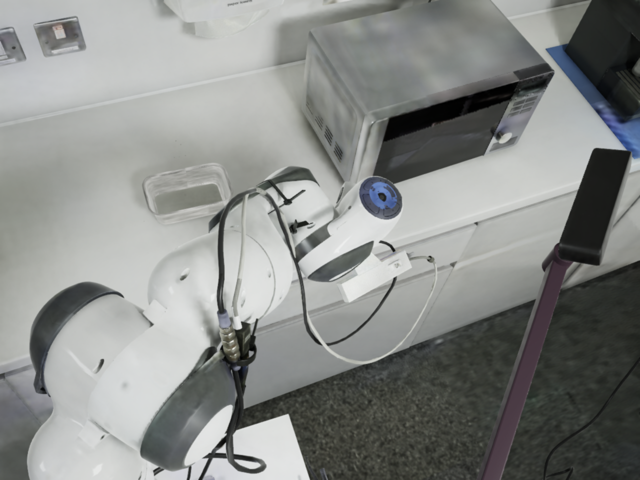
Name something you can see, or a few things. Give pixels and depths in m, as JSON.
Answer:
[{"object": "grey microwave", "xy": [406, 97], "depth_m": 1.252}, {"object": "blue cloth", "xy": [626, 135], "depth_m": 1.627}, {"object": "clear plastic box", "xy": [212, 181], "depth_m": 1.406}]

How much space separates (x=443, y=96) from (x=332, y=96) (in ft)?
0.744

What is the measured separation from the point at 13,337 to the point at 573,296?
197.3 centimetres

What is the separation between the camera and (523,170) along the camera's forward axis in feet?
5.016

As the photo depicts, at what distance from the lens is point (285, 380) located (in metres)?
1.867

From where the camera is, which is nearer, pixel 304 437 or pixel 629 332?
pixel 304 437

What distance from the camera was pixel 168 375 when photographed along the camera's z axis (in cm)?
57.3

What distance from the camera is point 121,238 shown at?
130.7 centimetres

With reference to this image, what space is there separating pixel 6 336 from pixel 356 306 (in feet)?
2.640

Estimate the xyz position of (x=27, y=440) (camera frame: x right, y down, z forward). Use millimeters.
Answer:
(-665, 456, 1451)

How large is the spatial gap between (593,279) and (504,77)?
1425mm

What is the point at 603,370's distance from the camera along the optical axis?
2.264m

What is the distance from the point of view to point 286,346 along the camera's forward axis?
5.402 ft

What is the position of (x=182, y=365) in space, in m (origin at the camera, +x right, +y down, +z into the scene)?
(-0.125, 0.115, 0.582)

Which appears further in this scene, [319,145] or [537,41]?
[537,41]

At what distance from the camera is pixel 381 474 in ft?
6.513

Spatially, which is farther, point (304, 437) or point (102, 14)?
point (304, 437)

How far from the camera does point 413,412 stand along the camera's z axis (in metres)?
2.105
